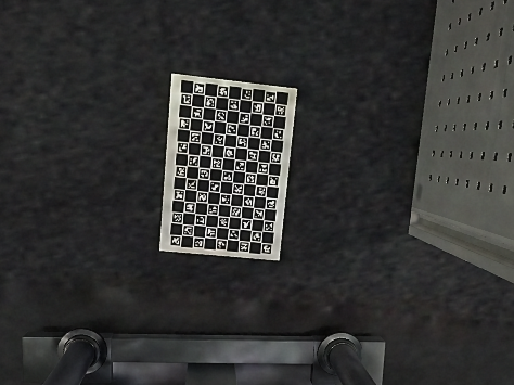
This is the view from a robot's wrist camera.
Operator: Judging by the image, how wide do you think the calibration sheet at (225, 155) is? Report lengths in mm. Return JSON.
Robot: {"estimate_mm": 209}
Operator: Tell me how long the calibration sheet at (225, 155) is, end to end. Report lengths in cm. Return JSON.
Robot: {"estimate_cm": 29.6}
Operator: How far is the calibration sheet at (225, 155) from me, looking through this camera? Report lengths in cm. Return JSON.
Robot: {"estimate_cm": 109.9}
